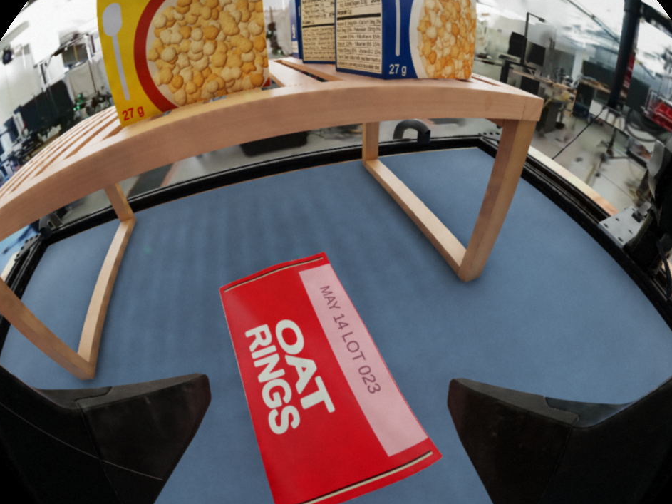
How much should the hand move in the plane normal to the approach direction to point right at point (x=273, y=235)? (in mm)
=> 70 millimetres left, then 73 millimetres up
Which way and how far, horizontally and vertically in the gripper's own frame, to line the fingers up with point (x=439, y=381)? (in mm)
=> 74 millimetres right, then 41 millimetres down
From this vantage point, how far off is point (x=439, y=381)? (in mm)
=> about 173 millimetres
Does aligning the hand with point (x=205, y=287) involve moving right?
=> no
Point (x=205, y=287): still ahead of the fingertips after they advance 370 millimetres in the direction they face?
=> no
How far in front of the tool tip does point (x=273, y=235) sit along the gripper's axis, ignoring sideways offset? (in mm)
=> about 211 millimetres
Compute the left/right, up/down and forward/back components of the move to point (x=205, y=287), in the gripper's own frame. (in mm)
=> 126 millimetres left, then 19 millimetres up, then 161 millimetres forward
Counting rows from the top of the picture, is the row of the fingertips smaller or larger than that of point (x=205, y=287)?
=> larger
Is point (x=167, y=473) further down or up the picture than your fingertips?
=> down
